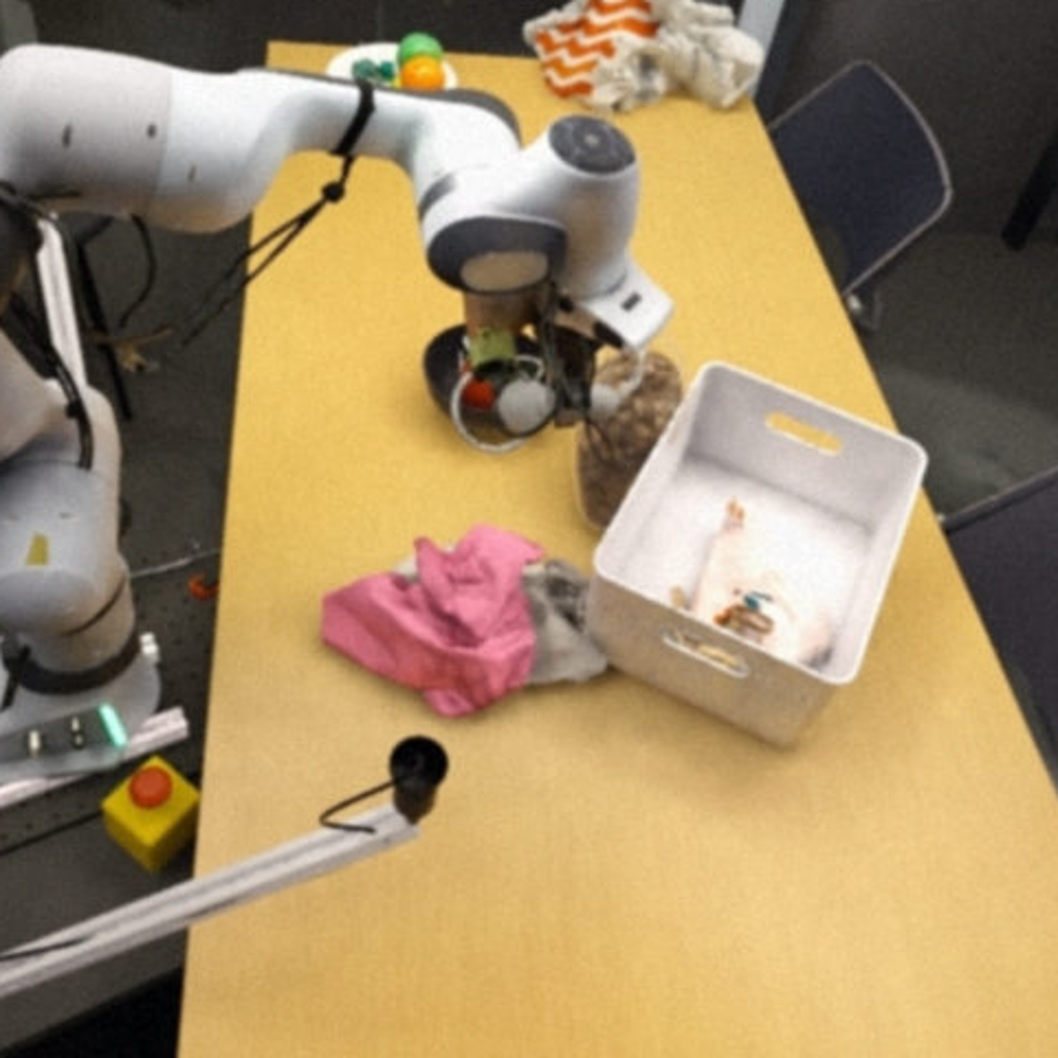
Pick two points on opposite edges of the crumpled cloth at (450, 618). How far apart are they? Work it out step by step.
Actual span: about 22.8 cm
Edge pixels: (323, 606), (531, 627)
Span in pixels = sqrt((531 - 323)^2 + (627 - 606)^2) = 209 px
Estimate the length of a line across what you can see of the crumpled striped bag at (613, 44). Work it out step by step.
Actual span: about 39.4 cm
Edge pixels: (535, 50), (745, 34)
Span in pixels = sqrt((745 - 535)^2 + (50 - 34)^2) = 211 px
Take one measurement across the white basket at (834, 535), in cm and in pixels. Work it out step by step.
Actual span: about 29.4 cm
Edge pixels: (629, 492), (877, 608)
Span in pixels = sqrt((877 - 629)^2 + (608 - 492)^2) = 274 px
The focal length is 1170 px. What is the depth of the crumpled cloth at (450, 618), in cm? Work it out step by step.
Depth = focal length * actual span / span in pixels = 1170 * 22.8 / 209 = 127.6 cm
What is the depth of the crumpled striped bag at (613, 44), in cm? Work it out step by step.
Depth = focal length * actual span / span in pixels = 1170 * 39.4 / 211 = 218.5 cm
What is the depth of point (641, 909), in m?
1.128
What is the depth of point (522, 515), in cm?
144.9
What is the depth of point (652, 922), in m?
1.121
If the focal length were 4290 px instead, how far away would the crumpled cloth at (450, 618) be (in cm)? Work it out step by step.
Depth = focal length * actual span / span in pixels = 4290 * 22.8 / 209 = 468.0 cm
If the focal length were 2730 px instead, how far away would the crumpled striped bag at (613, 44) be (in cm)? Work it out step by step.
Depth = focal length * actual span / span in pixels = 2730 * 39.4 / 211 = 509.8 cm
